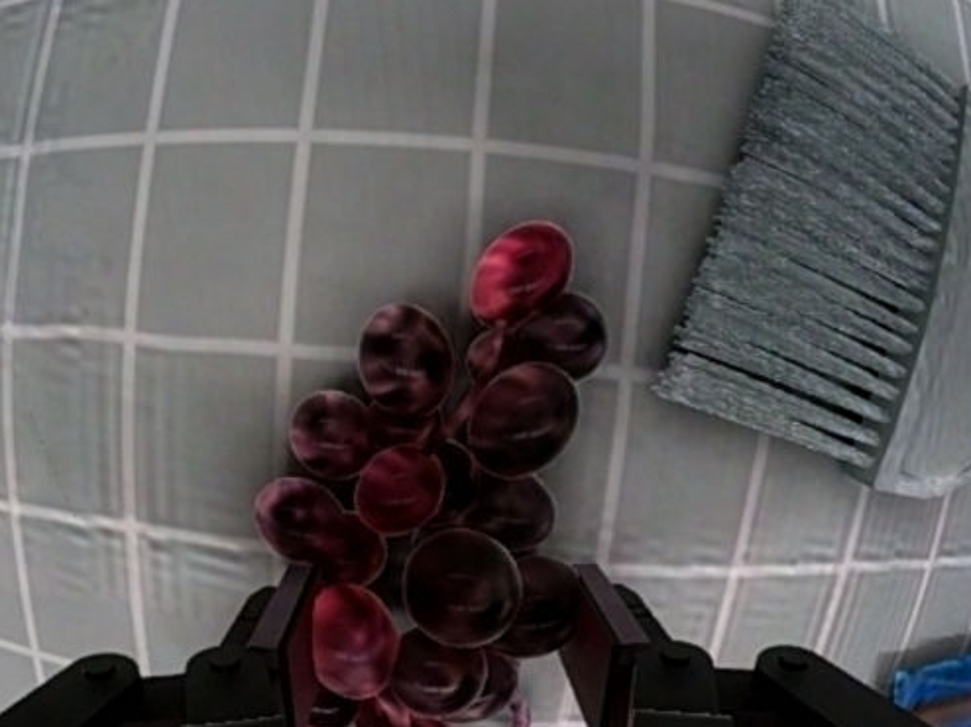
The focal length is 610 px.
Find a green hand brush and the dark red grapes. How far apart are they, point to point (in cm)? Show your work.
Green hand brush: at (954, 311), depth ≈ 11.5 cm
Dark red grapes: at (531, 317), depth ≈ 11.4 cm
Offset in the image plane ≈ 11.9 cm
Depth offset = 11.5 - 11.4 = 0.1 cm
Distance = √(offset in the image plane² + depth offset²) = √(11.9² + 0.1²) = 11.9 cm
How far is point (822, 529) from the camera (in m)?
0.14
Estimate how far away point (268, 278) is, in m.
0.13
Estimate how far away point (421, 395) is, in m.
0.11
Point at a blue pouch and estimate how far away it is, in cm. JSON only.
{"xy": [970, 688], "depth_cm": 12.9}
